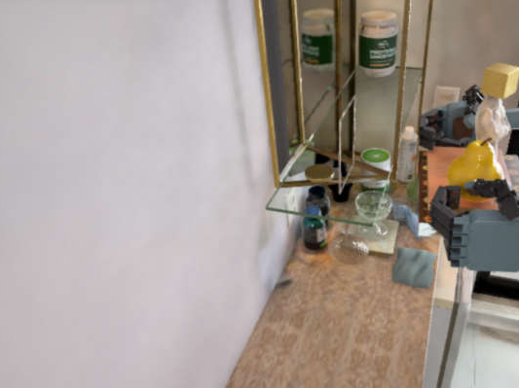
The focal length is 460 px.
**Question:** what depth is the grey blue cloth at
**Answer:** ~1.294 meters.

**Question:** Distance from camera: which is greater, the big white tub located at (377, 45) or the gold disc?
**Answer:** The big white tub.

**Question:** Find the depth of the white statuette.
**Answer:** ~0.813 meters.

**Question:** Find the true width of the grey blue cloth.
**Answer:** ~0.108 meters.

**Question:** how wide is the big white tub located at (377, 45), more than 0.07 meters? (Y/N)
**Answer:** Y.

